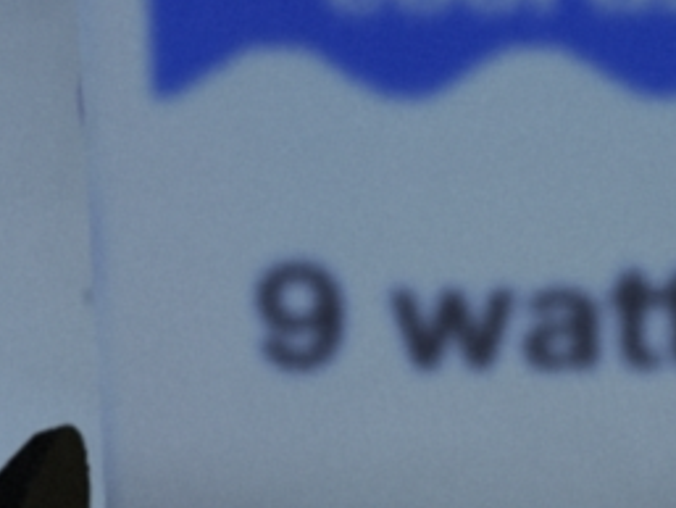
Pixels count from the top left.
Pixel (637, 169) appears at a camera distance of 7.8 centimetres.
From where the picture was taken, pixel (540, 46) is about 7.8 centimetres away.
Pixel (266, 448) appears at a camera distance of 8.2 centimetres.
Pixel (482, 119) appears at a camera distance of 7.8 centimetres.
Measured from the camera, pixel (251, 422) is 8.2 centimetres away.
The estimated depth of pixel (351, 304) from the camera is 8.0 centimetres.
The camera is separated from pixel (303, 80) by 7.9 centimetres.
Pixel (303, 80) lies at a distance from pixel (637, 169) of about 1.7 centimetres.
